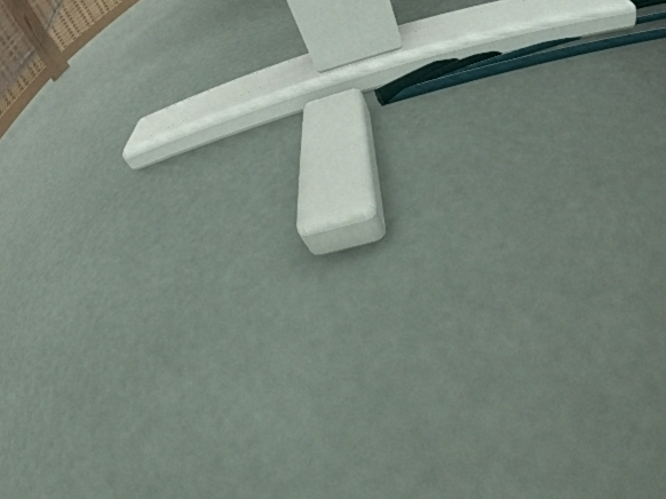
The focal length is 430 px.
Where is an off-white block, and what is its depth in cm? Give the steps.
Location: (327, 165)
Endpoints: (298, 177), (377, 167)
Span in the image = √((377 − 298)² + (177 − 167)²) = 80 px
Physical span ≈ 5.3 cm
Depth = focal length × physical span / span in the image = 430 × 5.3 / 80 = 28.5 cm
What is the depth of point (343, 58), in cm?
36.5
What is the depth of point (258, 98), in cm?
38.0
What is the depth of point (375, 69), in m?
0.365
